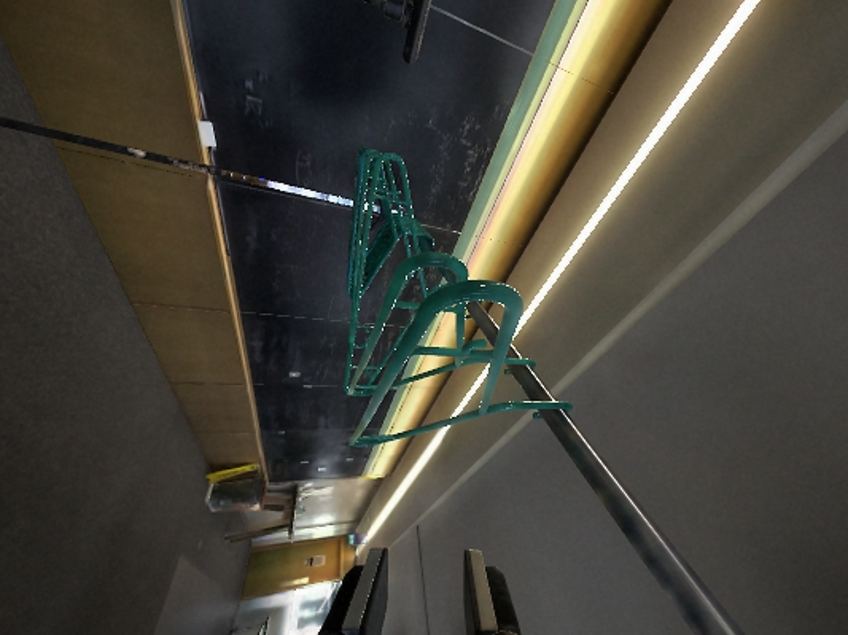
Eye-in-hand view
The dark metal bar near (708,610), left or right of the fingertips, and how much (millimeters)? right: 176 millimeters
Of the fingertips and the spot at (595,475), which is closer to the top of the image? the spot at (595,475)
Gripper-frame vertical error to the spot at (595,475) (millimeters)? down: 25 millimeters
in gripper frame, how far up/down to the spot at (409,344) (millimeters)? up: 88 millimeters
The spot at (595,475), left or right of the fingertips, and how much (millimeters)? right: 147 millimeters
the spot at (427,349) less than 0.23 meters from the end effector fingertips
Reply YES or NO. YES
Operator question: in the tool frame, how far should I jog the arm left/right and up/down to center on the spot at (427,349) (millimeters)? left: 1 millimeter, up: 86 millimeters
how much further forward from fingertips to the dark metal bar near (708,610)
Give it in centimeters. around 8.6 centimeters
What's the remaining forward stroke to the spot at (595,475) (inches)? around 6.3 inches
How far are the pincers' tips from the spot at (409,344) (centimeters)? around 9.0 centimeters
